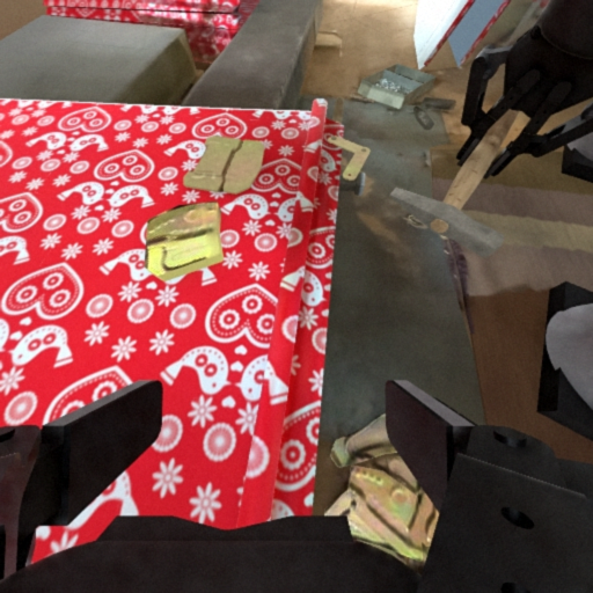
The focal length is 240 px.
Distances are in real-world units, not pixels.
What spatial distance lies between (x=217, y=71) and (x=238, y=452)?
481mm

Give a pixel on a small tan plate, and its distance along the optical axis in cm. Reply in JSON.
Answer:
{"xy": [219, 162], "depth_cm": 24.3}

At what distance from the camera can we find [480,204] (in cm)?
39.1

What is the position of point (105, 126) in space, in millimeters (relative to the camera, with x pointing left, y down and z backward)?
(230, -205, -287)

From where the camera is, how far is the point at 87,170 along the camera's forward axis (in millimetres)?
256

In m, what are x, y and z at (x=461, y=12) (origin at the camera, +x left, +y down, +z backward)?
(-0.352, -0.606, -0.508)

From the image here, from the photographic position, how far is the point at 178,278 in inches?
7.76

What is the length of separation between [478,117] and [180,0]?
72.9 centimetres

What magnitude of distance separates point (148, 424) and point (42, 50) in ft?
2.27

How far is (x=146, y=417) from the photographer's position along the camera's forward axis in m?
0.08

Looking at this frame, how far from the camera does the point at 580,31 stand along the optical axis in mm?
169

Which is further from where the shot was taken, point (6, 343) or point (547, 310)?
point (547, 310)

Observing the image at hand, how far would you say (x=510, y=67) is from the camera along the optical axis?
0.716 ft

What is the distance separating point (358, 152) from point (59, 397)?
1.054 feet

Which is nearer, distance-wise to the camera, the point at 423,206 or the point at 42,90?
the point at 423,206

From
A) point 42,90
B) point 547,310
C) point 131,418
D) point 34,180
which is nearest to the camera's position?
point 131,418

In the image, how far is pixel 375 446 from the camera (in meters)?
0.22

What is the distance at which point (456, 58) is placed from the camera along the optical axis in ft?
2.19
